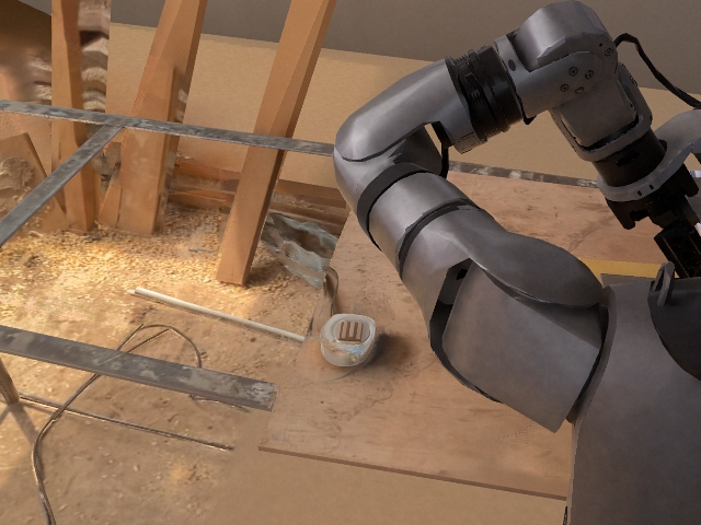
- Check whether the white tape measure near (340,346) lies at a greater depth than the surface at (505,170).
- No.
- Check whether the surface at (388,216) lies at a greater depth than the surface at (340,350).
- No.
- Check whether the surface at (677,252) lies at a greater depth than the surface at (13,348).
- No.
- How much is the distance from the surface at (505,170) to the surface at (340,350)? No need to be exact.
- 42 centimetres.
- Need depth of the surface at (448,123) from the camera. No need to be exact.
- 48 centimetres.
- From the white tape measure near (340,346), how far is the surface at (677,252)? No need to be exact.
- 29 centimetres.
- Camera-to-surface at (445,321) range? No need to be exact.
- 43 centimetres.
